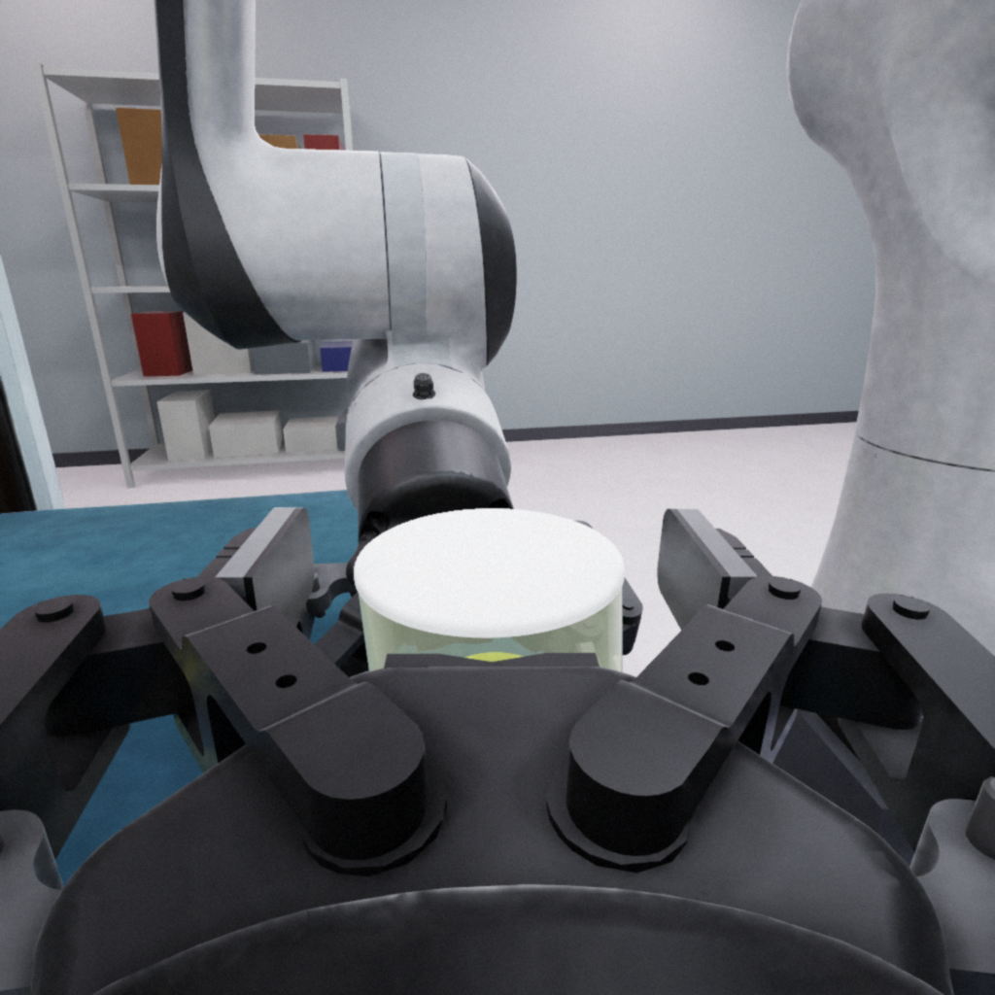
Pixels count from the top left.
The hand-frame displacement from the fingertips to the point at <110, 815> is 17.8 cm to the left, 17.9 cm down and 7.9 cm forward.
In this image, the point at <878, 482> sits on the gripper's right.
To bring the tool in line with the point at <986, 429>, nudge it right.
In the pointing direction, the distance still to close between the jaws and the point at <986, 429> is 10.9 cm.
Only counting the approach direction, the point at <878, 482> is forward of the fingertip plane by 14.0 cm.
